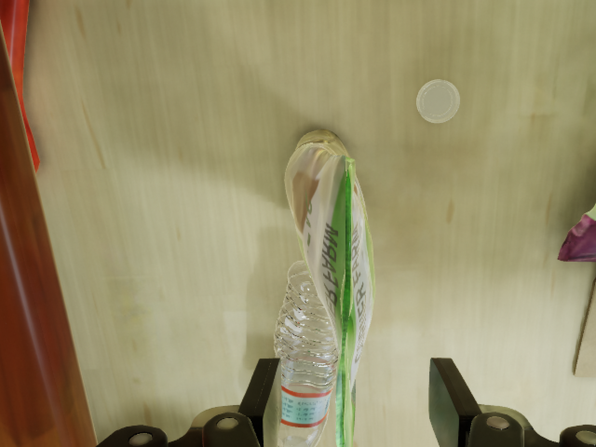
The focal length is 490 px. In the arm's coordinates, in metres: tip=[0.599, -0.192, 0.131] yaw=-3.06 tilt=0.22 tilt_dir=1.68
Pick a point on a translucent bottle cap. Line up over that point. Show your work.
Translucent bottle cap: at (432, 104)
Going straight down, the gripper lands at: (350, 305)
Gap right in the picture ≈ 0.063 m
Gap up in the picture ≈ 0.060 m
Picture right, in the arm's axes = (cos(yaw), sin(yaw)) = (cos(-3.06), sin(-3.06)) = (-0.997, -0.082)
Picture up, in the arm's axes = (-sin(yaw), cos(yaw)) = (0.082, -0.997)
Move = gap right * picture right + gap up * picture up = 0.063 * (-0.997, -0.082) + 0.060 * (0.082, -0.997) = (-0.058, -0.065) m
Goal = tip + move = (0.599, -0.192) + (-0.058, -0.065) = (0.541, -0.257) m
Length of the move = sqrt((-0.058)^2 + (-0.065)^2) = 0.087 m
Already lined up (within 0.02 m)? 0.087 >= 0.02, so no
